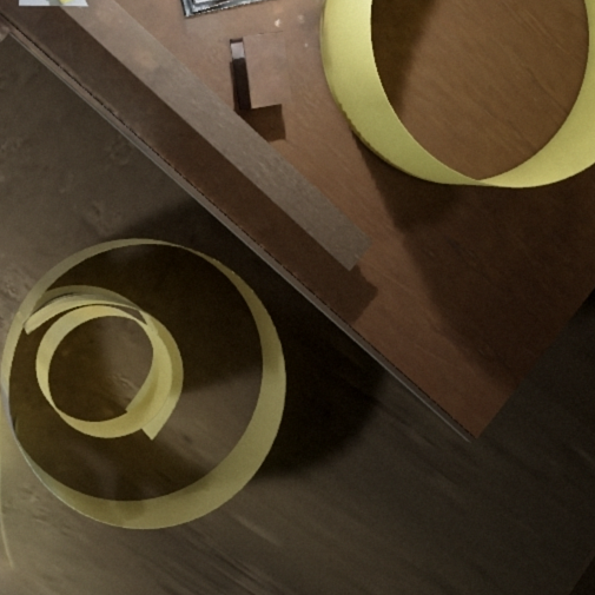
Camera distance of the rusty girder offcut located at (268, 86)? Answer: around 3.06 meters
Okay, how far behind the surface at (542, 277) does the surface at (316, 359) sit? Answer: around 0.56 meters
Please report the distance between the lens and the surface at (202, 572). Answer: around 3.98 meters
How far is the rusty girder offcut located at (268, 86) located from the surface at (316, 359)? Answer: around 1.17 meters
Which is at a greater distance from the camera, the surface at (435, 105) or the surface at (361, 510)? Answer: the surface at (361, 510)
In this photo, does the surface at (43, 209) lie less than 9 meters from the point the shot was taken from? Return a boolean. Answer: true
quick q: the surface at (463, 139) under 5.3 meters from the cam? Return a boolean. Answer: true
